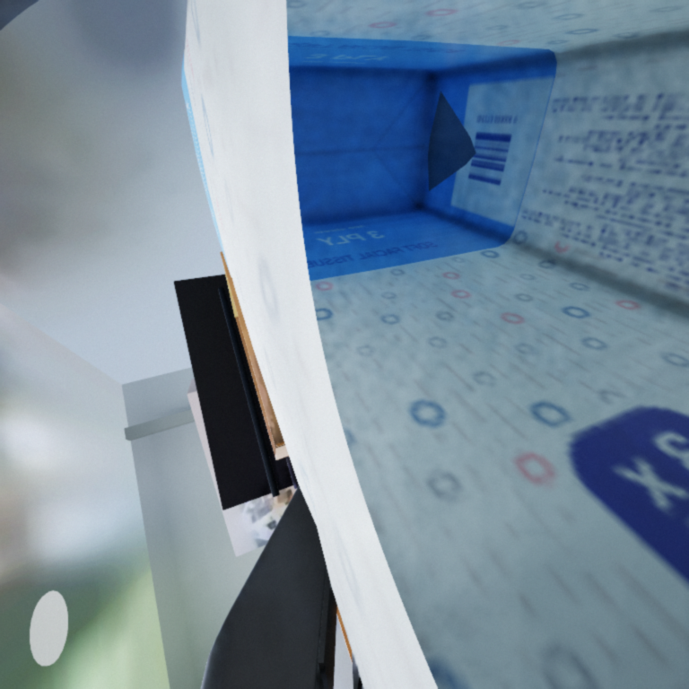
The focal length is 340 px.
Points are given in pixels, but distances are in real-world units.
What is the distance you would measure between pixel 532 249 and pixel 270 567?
0.608ft

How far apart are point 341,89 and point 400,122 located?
46mm

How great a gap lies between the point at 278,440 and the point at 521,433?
0.720 meters

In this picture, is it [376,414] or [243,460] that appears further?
[243,460]

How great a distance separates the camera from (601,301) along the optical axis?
13.7cm

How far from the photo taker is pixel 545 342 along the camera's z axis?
0.115 metres

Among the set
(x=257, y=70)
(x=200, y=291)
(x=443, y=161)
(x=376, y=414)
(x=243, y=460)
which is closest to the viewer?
(x=257, y=70)

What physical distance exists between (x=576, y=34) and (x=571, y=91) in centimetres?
3.5

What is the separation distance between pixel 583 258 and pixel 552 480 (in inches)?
5.07

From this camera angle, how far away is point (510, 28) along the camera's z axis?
0.106m

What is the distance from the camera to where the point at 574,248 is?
0.160 meters

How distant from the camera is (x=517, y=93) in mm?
169

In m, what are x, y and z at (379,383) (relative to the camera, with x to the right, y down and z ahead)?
(0.010, 0.011, 0.098)

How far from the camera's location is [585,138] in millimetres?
146

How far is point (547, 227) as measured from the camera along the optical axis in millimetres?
170

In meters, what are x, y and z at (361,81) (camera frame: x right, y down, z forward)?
(0.010, -0.161, 0.205)

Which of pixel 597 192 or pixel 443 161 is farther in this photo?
pixel 443 161

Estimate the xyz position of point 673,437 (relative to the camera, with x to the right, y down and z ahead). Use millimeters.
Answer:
(79, 22, 81)

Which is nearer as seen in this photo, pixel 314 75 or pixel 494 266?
pixel 494 266

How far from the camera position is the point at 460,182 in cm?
22.0

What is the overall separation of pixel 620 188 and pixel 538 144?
0.047 m

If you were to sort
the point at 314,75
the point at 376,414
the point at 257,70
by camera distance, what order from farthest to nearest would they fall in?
the point at 314,75, the point at 376,414, the point at 257,70

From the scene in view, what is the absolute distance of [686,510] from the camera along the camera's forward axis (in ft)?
0.219
